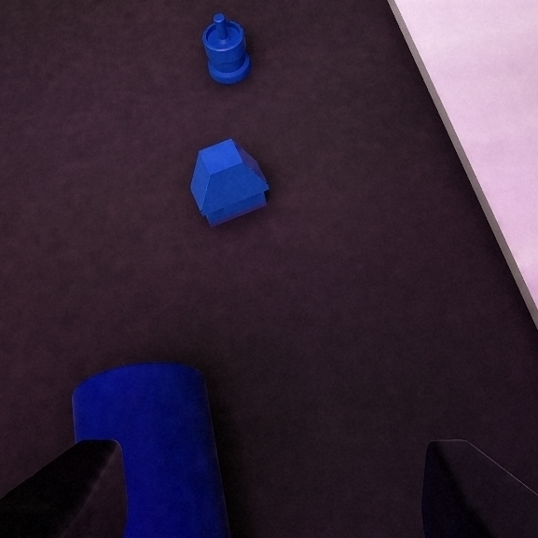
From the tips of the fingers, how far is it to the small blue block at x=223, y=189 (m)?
0.13 m
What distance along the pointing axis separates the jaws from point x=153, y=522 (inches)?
2 in
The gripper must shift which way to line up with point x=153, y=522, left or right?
Left
